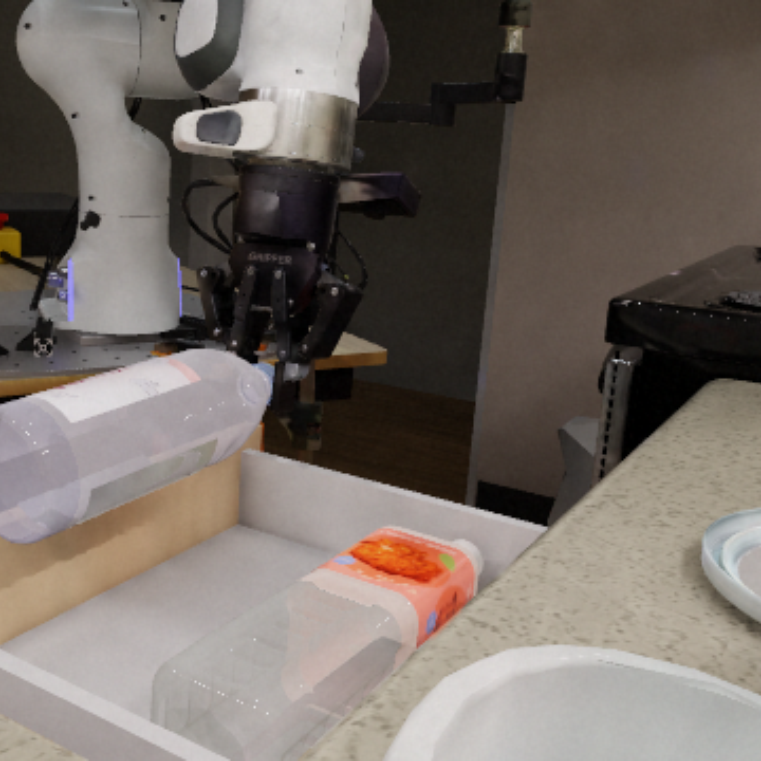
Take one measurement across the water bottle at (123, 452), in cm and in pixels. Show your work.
Physical size ≈ 8.0 cm
Opposite edges: (97, 374), (139, 498)
Size in pixels = √((139 - 97)² + (498 - 374)²) = 131 px
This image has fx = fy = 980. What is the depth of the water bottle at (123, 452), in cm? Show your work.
Depth = focal length × physical size / size in pixels = 980 × 8.0 / 131 = 59.8 cm
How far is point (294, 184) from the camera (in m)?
0.69
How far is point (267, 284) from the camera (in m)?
0.73
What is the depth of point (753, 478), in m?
0.65
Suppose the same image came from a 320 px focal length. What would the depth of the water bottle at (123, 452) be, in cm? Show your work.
Depth = focal length × physical size / size in pixels = 320 × 8.0 / 131 = 19.5 cm
